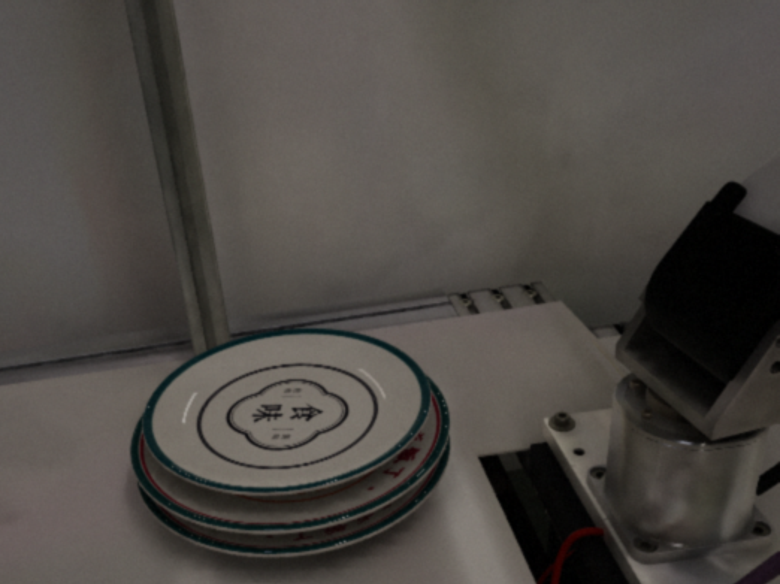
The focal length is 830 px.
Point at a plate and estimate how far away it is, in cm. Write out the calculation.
Pixel: (302, 420)
Edges: (143, 435), (430, 388)
Span in pixels = sqrt((430 - 143)^2 + (435 - 388)^2) = 291 px
Actual span: about 18.2 cm
Depth = focal length * actual span / span in pixels = 830 * 18.2 / 291 = 51.9 cm
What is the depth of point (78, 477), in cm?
59.1
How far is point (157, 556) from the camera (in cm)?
51.3
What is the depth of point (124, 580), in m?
0.498
